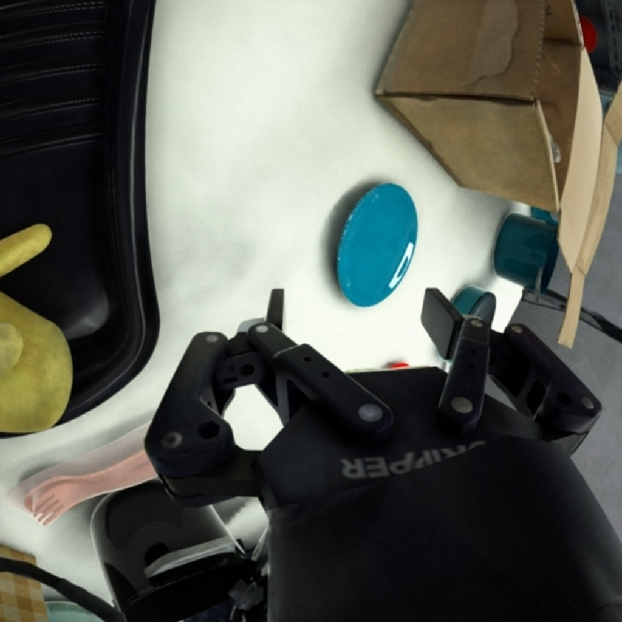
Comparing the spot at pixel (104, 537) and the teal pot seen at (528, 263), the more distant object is the teal pot seen at (528, 263).
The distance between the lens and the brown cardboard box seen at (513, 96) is 12 cm.
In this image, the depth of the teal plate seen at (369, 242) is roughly 23 cm.
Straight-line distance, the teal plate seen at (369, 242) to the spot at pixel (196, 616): 41 cm.
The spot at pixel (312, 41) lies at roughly 15 cm from the camera.
